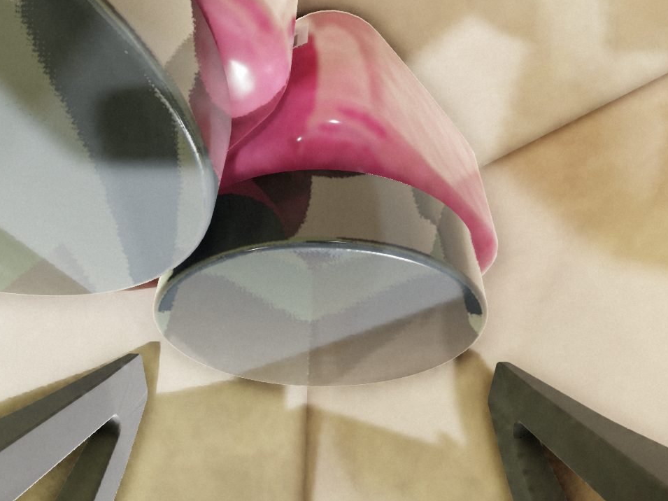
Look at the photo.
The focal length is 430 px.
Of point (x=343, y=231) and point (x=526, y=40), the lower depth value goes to point (x=343, y=231).
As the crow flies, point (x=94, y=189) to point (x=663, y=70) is 15 cm.
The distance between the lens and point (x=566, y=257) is 12 cm.
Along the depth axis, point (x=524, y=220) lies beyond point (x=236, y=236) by 5 cm.
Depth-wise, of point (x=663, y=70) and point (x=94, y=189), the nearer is point (x=94, y=189).
